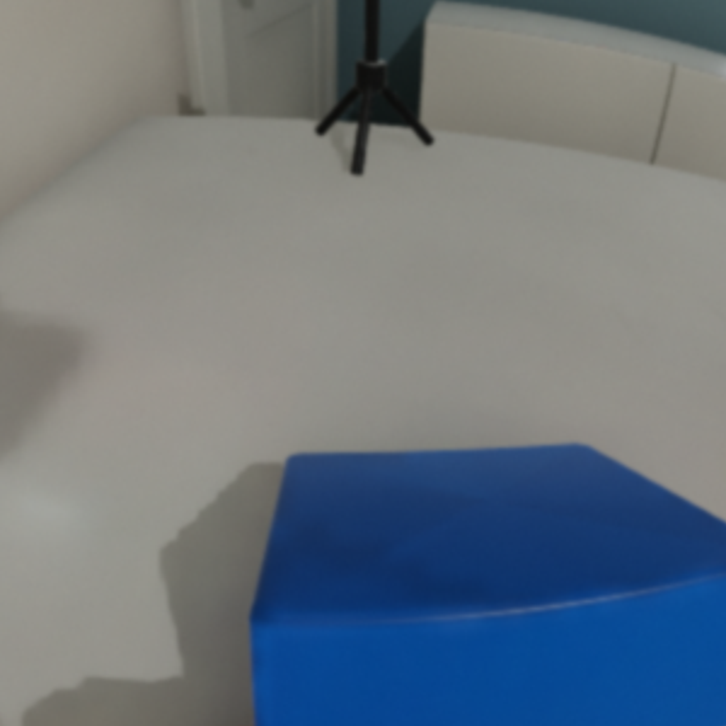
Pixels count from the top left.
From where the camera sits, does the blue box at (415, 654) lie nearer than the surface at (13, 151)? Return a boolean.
true

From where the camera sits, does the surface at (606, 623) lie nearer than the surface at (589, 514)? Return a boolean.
true

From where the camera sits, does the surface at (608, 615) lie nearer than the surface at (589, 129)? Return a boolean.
true

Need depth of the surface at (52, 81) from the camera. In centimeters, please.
40.4cm

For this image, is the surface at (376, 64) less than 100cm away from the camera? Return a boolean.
true

